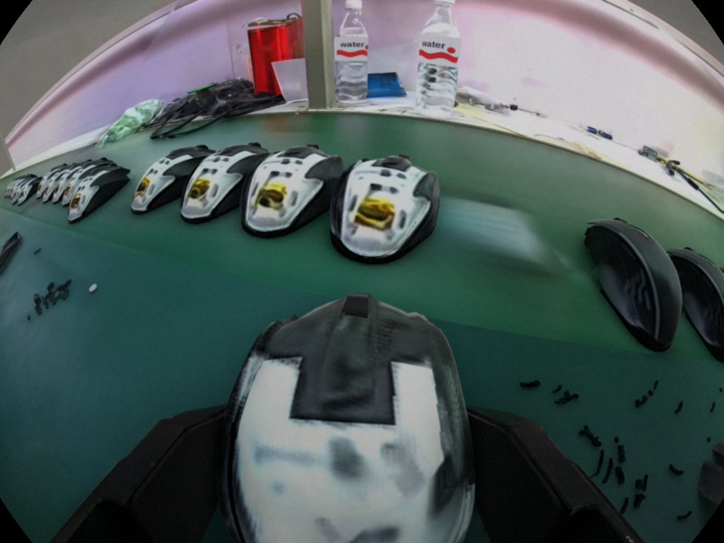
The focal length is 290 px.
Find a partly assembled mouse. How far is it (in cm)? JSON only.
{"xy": [372, 220], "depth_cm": 17.2}
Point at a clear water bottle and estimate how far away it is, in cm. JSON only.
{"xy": [446, 39], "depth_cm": 34.0}
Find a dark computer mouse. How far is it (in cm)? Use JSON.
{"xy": [633, 254], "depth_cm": 13.2}
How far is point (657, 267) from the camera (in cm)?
12.0
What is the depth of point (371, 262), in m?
0.173
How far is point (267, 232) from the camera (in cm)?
19.2
